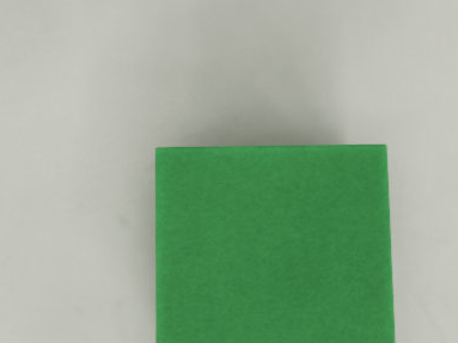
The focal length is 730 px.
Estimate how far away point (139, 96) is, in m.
0.205
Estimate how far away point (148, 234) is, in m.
0.201
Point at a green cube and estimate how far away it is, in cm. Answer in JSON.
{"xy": [236, 298], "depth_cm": 15.1}
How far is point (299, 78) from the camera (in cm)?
21.0
